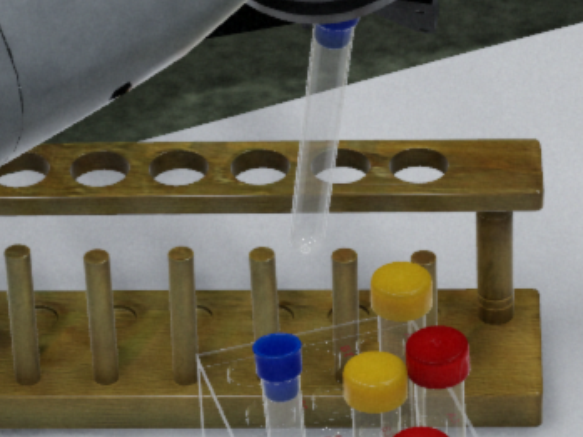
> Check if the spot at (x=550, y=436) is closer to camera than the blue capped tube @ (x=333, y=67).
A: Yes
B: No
B
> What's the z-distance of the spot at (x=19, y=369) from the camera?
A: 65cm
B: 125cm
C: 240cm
B
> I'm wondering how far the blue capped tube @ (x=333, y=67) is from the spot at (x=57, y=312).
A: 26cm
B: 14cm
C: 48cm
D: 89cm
A
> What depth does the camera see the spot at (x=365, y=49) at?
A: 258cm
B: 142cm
A
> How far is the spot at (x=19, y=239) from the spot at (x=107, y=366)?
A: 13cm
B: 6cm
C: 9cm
A
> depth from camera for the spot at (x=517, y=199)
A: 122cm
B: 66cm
A
